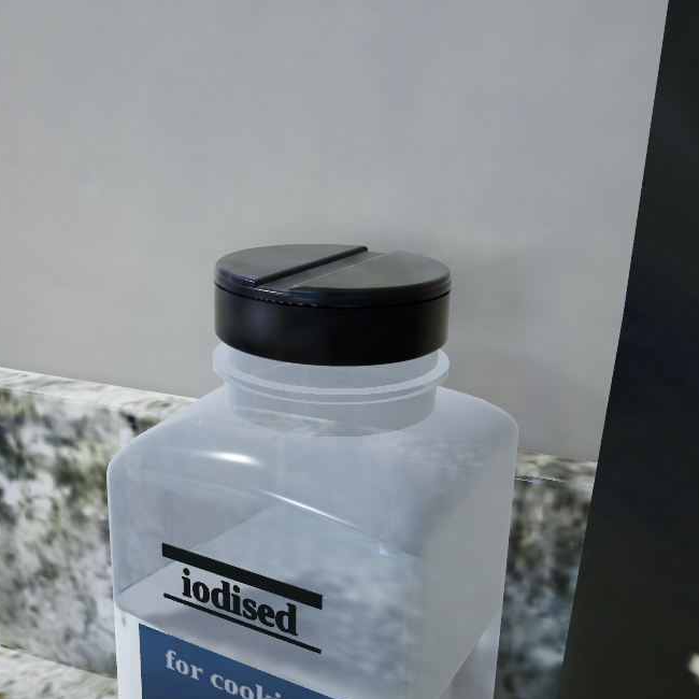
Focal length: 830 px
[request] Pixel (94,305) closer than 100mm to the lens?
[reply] No.
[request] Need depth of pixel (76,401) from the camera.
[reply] 271mm, roughly.
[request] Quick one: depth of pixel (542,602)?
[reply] About 235mm from the camera.
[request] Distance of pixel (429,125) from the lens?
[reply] The camera is 229mm from pixel (429,125).
